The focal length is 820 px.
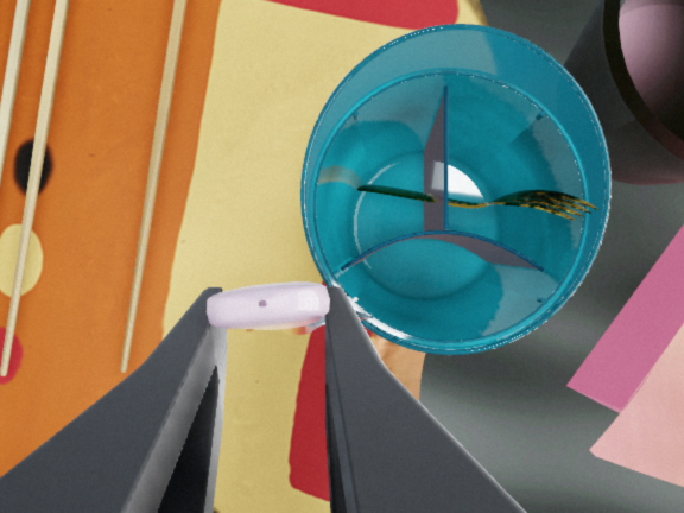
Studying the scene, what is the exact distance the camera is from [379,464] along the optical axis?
0.310 feet

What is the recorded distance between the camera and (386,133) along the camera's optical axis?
1.319ft

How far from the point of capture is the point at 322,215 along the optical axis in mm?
360

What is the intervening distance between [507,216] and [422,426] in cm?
34.1

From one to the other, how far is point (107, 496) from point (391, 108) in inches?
11.87

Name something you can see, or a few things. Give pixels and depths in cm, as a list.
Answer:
- gold fork (544, 195): 34.4 cm
- silver spoon (296, 306): 12.8 cm

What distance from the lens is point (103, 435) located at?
0.328 ft

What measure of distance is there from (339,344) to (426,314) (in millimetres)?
282

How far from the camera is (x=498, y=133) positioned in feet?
1.282

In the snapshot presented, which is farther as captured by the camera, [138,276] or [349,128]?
[138,276]

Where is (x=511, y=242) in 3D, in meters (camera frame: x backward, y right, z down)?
(-0.423, 0.087, -0.007)

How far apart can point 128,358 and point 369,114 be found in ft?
0.645

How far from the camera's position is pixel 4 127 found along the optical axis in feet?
1.475

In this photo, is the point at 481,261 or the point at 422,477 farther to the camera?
the point at 481,261

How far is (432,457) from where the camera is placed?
9.6 cm

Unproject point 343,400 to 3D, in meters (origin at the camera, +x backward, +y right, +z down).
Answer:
(-0.109, 0.000, 0.019)

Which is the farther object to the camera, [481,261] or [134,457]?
[481,261]

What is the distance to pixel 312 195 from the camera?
1.124 feet
